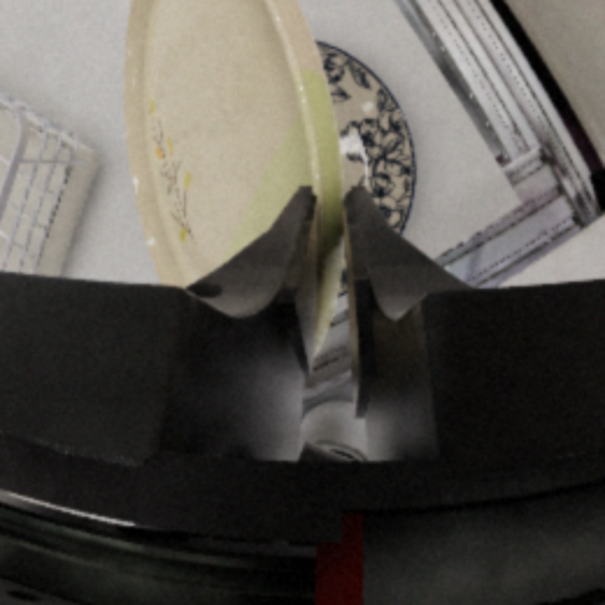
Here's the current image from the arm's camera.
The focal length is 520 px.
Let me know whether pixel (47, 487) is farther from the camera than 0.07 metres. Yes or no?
no

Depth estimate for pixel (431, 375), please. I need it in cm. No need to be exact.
3

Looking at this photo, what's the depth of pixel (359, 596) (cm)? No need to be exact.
3

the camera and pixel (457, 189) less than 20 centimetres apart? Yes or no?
no

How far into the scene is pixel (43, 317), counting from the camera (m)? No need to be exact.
0.03

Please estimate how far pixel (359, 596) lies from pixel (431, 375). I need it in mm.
15

